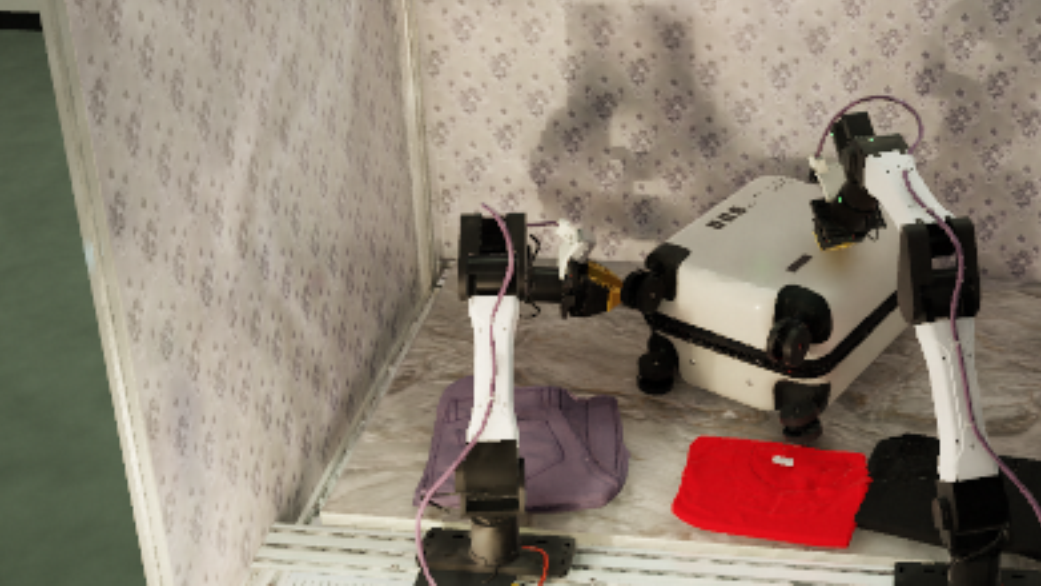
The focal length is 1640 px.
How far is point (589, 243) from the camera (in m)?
2.489
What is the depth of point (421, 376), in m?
2.518
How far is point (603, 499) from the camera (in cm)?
221.3
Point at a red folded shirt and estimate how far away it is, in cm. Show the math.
Position in the image: (797, 494)
Opposite edges: (682, 480), (862, 502)
Apparent span = √((862 − 682)² + (502 − 480)²) = 181 px
Physical span ≈ 24.8 cm
Distance = focal length × physical span / apparent span = 1640 × 24.8 / 181 = 224.7 cm
